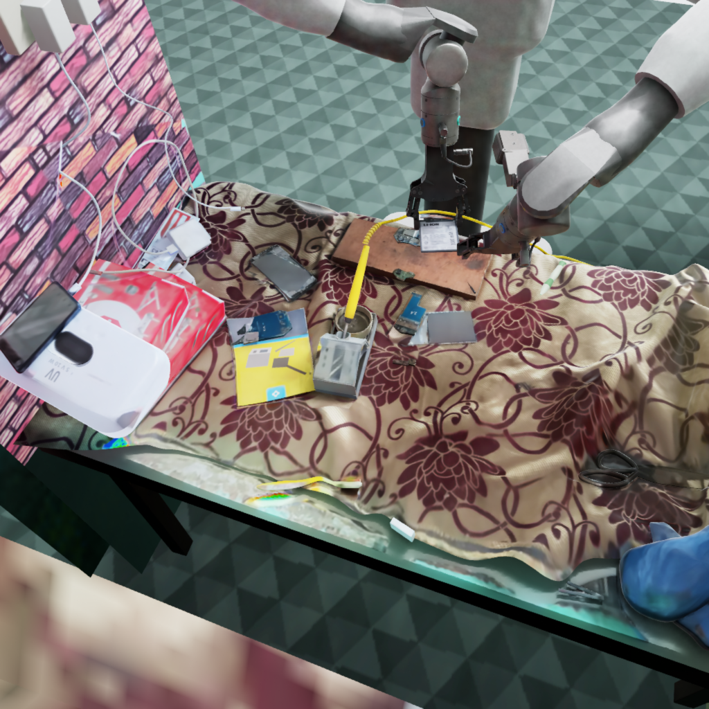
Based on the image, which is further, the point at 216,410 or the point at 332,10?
the point at 216,410

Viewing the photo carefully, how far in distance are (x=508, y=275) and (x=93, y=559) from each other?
1162mm

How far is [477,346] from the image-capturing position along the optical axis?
116.9 centimetres

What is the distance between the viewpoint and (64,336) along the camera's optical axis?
986 mm

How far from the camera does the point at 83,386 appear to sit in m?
0.95

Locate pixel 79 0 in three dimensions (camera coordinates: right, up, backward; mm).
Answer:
(-381, 492, -937)

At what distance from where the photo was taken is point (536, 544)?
0.94 meters

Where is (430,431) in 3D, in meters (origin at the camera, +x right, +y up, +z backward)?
(0.119, -0.120, -1.061)

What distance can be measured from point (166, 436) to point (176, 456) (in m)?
0.04

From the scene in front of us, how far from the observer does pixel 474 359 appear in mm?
1155

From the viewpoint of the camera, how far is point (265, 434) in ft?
3.58

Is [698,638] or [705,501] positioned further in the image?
[705,501]

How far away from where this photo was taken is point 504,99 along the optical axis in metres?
1.16

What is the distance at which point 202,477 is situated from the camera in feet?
3.52

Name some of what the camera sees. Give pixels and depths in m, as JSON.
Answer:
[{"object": "white rounded box", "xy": [113, 372], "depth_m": 0.968}, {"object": "grey soldering iron stand", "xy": [342, 361], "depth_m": 1.092}, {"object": "black phone", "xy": [29, 329], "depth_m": 0.980}, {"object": "yellow booklet", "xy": [277, 363], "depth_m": 1.167}, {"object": "grey phone battery", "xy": [434, 241], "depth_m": 1.109}, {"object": "grey rectangular sheet", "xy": [446, 325], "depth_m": 1.197}]

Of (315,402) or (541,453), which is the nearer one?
(541,453)

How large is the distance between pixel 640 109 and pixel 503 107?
1.499 feet

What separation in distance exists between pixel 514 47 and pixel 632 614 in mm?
848
